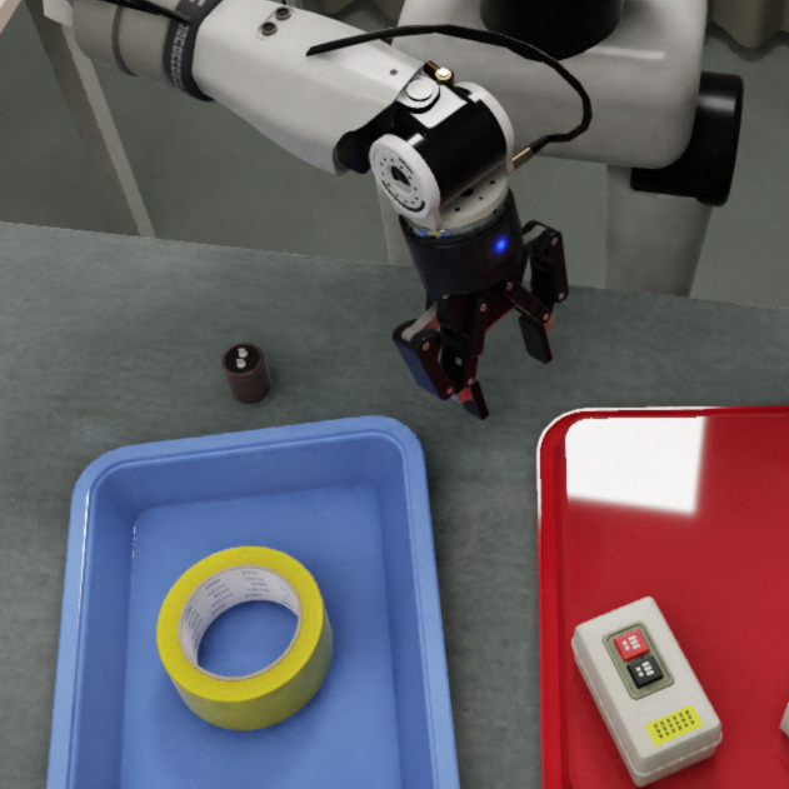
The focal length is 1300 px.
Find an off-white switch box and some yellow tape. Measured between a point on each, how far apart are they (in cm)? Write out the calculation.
Off-white switch box: at (630, 682), depth: about 79.6 cm
Yellow tape: at (295, 584), depth: about 87.0 cm
Gap in the image plane: about 22.0 cm
Depth gap = 87.0 - 79.6 = 7.4 cm
Straight-line distance = sqrt(gap in the image plane^2 + depth gap^2) = sqrt(22.0^2 + 7.4^2) = 23.2 cm
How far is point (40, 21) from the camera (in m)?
1.74
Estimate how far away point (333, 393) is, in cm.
103.1
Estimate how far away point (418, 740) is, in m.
0.83
